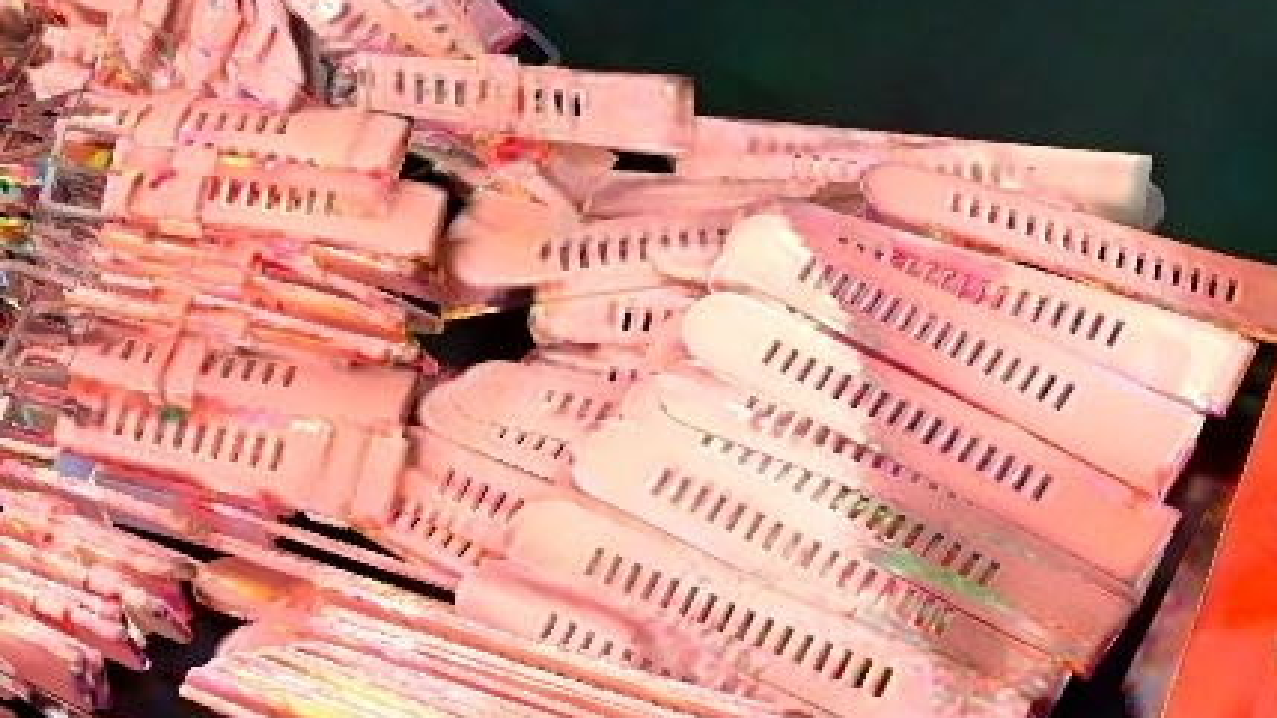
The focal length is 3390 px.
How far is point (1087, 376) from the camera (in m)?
0.769
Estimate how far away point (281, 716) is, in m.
0.737
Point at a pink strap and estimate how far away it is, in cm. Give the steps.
Location: (147, 180)
Edge pixels: (47, 164), (443, 232)
Apparent span = √((443 − 47)² + (232 − 164)²) = 402 px
Physical span ≈ 9.2 cm
Depth = focal length × physical span / apparent span = 3390 × 9.2 / 402 = 77.6 cm
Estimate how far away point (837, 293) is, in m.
0.794
